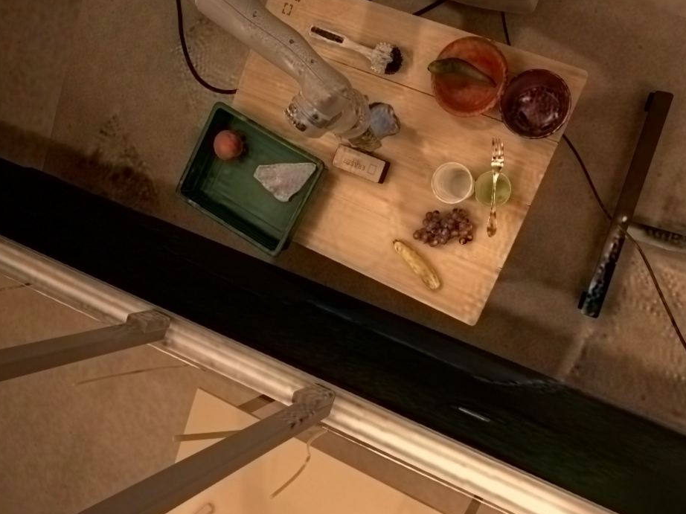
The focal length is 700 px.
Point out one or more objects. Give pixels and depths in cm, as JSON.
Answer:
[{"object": "purple bowl", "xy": [527, 97], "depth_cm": 150.0}, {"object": "green bin", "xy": [268, 225], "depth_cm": 174.9}, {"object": "dark red grapes", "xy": [434, 241], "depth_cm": 156.5}, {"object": "grey cloth", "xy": [280, 184], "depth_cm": 171.2}, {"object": "yellow banana", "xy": [417, 263], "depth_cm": 158.2}, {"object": "rectangular block", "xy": [370, 169], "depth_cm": 160.6}]

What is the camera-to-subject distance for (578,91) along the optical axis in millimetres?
1469

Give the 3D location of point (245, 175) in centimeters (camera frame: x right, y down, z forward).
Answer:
(-24.9, -20.8, 176.6)

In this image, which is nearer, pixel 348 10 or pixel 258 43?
pixel 258 43

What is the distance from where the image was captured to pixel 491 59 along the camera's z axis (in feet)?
4.930

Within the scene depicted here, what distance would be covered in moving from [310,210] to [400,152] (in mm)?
265

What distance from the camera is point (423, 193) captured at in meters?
1.601

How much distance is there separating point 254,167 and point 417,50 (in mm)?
493

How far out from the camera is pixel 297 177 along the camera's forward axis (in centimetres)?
169.8

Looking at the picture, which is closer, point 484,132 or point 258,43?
point 258,43

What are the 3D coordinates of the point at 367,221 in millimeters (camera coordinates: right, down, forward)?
(59, -85, 1654)

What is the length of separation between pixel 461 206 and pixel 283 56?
57.1 cm

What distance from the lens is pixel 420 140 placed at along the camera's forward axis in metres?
1.599

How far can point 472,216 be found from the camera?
1562 millimetres

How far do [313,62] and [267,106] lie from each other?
0.559 metres

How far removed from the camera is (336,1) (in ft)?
5.446

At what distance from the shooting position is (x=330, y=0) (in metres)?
1.666

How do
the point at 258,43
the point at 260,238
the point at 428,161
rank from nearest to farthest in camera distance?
the point at 258,43
the point at 428,161
the point at 260,238
